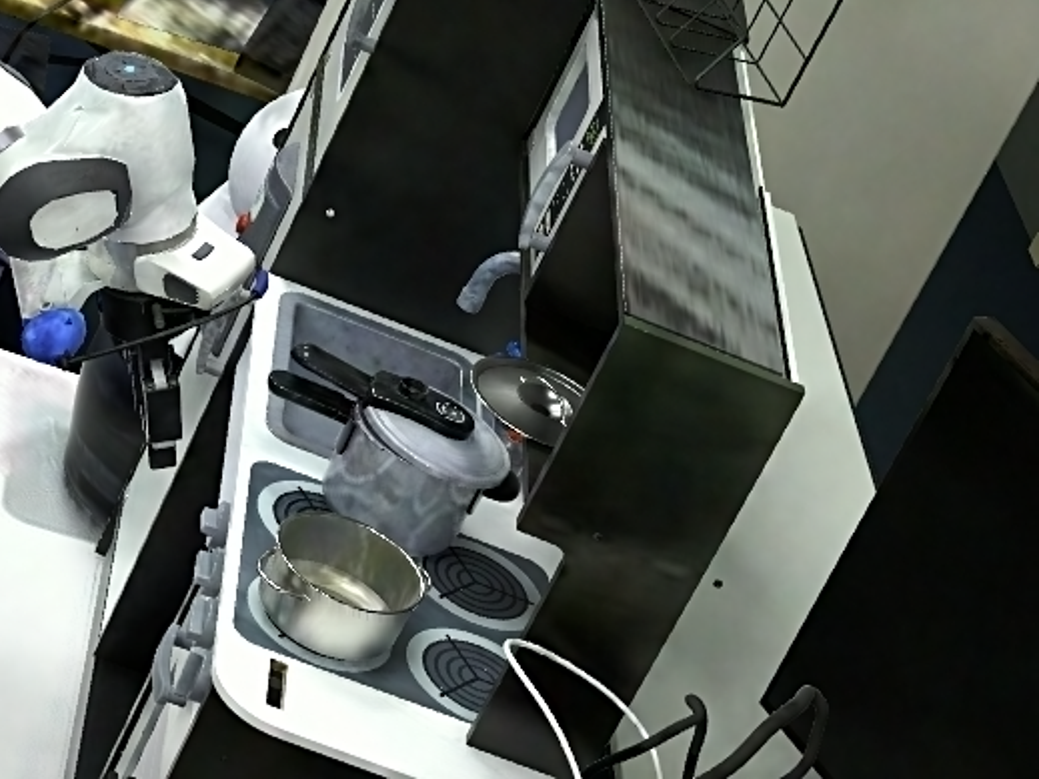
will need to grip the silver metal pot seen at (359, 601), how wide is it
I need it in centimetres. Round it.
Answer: 11
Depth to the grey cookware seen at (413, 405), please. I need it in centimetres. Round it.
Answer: 276
